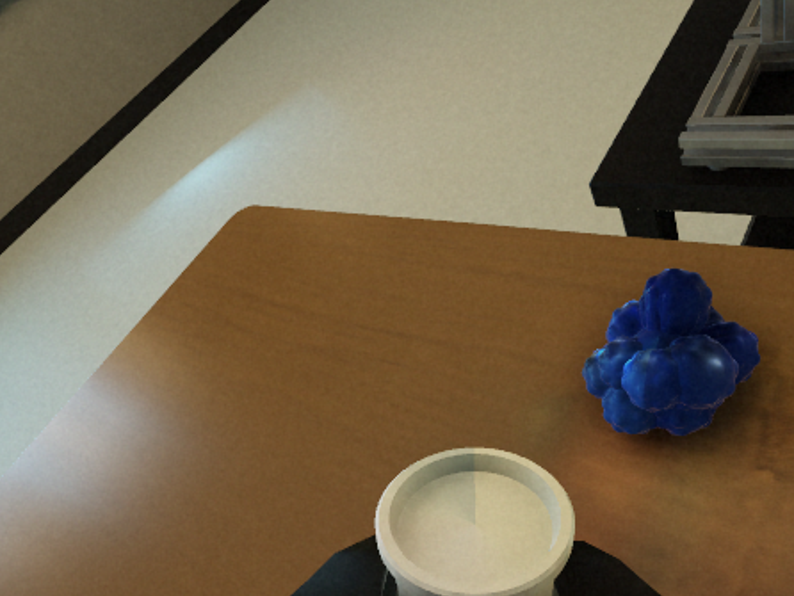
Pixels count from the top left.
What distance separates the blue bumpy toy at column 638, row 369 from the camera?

15.3 cm

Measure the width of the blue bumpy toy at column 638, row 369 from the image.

4.5 cm

